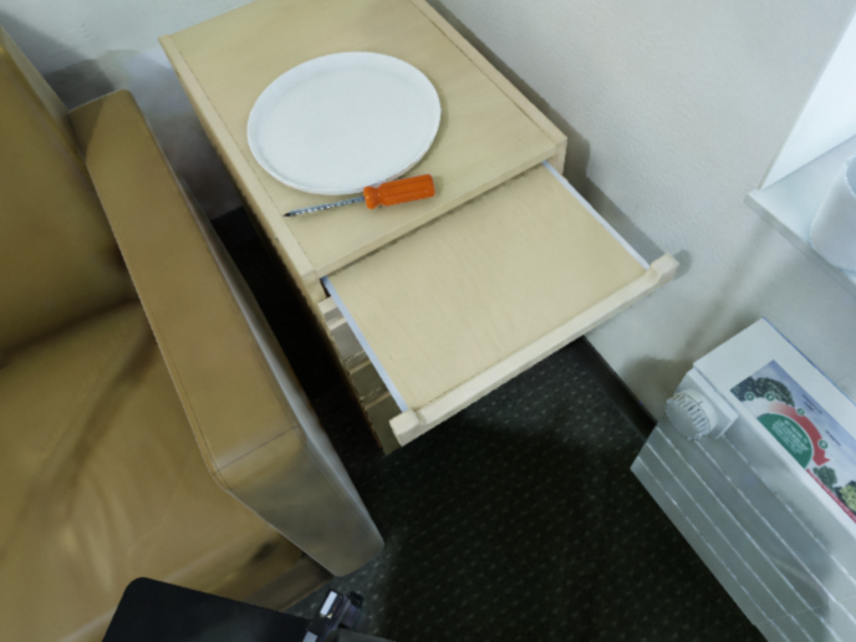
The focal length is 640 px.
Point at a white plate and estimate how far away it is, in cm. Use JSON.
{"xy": [322, 148], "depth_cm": 86.2}
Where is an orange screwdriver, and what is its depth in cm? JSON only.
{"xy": [402, 187], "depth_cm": 78.8}
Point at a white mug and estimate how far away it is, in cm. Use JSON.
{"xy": [854, 234], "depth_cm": 62.3}
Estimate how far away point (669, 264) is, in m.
0.76
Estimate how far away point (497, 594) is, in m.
1.22
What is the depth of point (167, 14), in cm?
118.8
